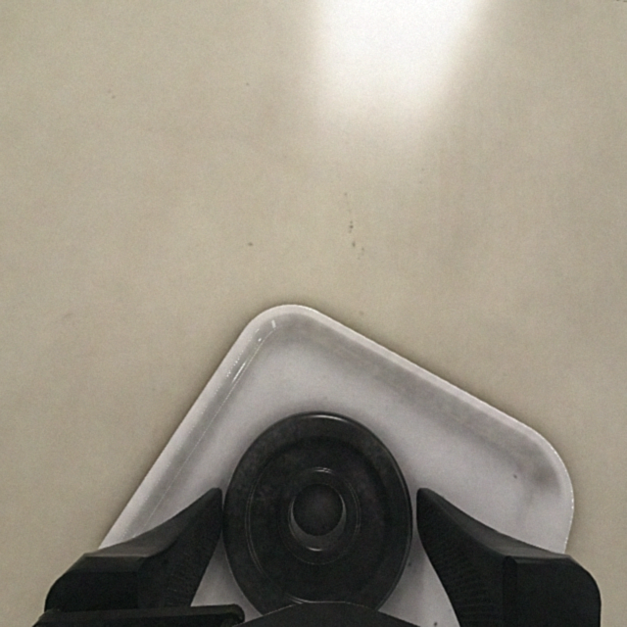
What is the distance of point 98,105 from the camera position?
0.763 feet

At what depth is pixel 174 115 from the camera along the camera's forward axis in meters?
0.231

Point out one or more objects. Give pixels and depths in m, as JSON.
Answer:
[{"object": "black plate", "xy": [281, 564], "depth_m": 0.130}]

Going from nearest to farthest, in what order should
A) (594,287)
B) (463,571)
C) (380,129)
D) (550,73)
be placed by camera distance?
(463,571) < (594,287) < (380,129) < (550,73)

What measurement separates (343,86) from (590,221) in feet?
0.735

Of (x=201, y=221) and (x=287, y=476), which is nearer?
(x=287, y=476)

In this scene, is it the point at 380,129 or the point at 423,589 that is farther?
the point at 380,129

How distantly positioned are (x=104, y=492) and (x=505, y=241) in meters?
0.295

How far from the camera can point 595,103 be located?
0.246m

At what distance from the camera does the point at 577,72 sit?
0.844 feet

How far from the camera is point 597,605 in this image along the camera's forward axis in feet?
0.250

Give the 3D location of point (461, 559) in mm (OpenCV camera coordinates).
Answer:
(53, 88, 101)

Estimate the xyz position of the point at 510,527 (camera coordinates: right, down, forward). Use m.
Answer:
(0.103, 0.112, 0.148)

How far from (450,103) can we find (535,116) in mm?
73

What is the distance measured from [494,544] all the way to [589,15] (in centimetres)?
47.2

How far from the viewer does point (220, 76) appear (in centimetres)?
24.5

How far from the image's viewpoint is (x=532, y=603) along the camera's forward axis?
0.076 m

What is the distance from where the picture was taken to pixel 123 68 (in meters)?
0.246
